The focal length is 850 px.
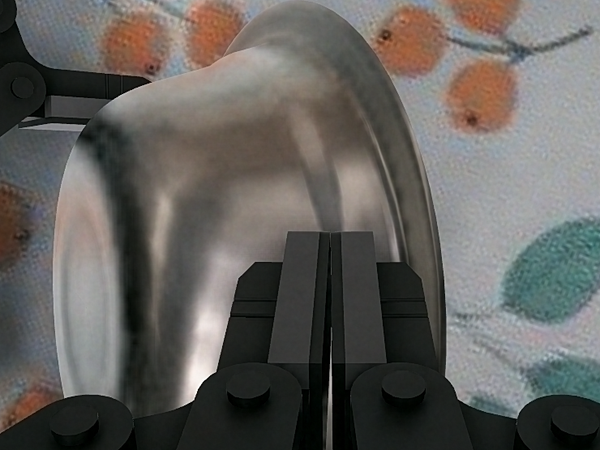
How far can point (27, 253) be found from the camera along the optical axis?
0.261 metres

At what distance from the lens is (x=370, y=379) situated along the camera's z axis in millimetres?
98

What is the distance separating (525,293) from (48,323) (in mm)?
146

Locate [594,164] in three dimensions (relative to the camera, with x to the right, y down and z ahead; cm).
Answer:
(9.0, -1.9, 25.6)

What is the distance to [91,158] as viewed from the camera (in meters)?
0.170

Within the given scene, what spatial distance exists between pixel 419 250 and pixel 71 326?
0.088 m

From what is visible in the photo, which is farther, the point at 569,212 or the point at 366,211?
the point at 569,212

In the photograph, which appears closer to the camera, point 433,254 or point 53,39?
point 433,254

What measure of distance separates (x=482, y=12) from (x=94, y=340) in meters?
0.153

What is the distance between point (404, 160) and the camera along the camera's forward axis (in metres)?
0.149

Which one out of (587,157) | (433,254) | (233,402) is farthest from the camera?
(587,157)

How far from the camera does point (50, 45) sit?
0.260 meters

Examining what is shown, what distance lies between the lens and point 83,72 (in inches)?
8.47

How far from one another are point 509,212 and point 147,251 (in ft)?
0.464

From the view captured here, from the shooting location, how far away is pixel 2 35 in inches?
7.99

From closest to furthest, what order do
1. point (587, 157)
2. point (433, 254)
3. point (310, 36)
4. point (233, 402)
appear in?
point (233, 402) < point (433, 254) < point (310, 36) < point (587, 157)

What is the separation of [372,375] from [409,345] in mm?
15

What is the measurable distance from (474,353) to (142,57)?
135 mm

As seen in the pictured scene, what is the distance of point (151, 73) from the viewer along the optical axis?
10.20 inches

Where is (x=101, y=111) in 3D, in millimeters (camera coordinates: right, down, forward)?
(-41, -24, 179)

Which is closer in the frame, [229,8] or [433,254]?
[433,254]

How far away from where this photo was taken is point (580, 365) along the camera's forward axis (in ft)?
0.847

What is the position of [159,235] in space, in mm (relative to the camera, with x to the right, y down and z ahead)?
(-24, 2, 148)
